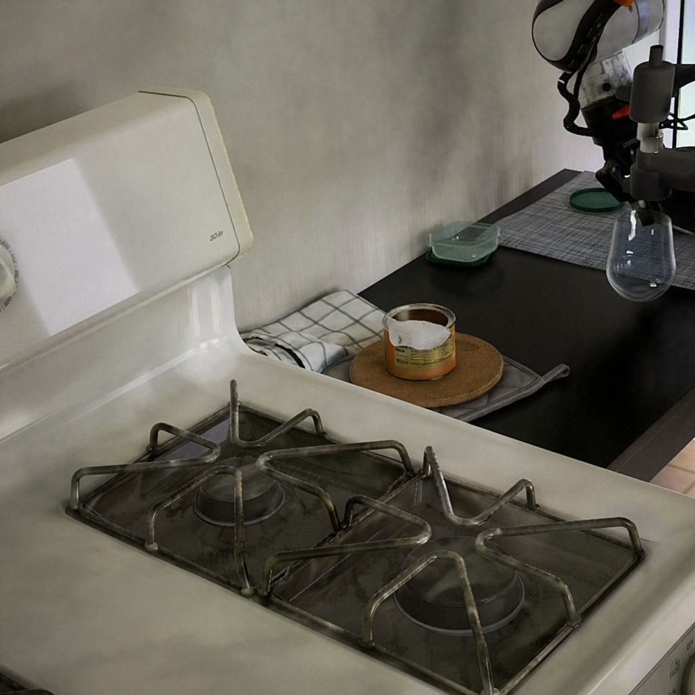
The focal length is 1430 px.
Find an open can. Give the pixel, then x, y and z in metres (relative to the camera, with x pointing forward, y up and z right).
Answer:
[405,352], at (1.662, -0.006, 0.068)

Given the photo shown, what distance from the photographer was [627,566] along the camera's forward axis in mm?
1092

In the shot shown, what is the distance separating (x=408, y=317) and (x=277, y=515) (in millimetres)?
562

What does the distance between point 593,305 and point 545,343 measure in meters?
0.127

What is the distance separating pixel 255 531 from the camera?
119.6cm

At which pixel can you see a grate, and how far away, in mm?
(235, 472), 1184 mm

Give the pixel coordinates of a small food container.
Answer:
[480, 242]

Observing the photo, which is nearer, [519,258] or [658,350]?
[658,350]

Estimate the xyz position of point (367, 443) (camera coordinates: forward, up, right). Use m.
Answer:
(1.213, -0.082, 0.017)

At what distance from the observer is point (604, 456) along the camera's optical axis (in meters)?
1.543

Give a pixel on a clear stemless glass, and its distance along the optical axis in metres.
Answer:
[645,253], 1.824 metres

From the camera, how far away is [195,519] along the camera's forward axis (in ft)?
3.985

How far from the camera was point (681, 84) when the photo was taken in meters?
1.878

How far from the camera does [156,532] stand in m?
1.214

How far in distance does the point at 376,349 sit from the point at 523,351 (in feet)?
0.604

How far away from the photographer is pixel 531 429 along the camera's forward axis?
1.604 meters

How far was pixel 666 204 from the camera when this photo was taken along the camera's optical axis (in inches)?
80.29

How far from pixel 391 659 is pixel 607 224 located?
122.8 centimetres

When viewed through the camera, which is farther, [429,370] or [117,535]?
[429,370]

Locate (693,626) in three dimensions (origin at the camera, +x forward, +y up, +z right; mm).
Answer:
(1062, -208, 258)

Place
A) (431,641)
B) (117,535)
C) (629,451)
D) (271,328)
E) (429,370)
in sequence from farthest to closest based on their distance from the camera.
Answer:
1. (271,328)
2. (429,370)
3. (629,451)
4. (117,535)
5. (431,641)
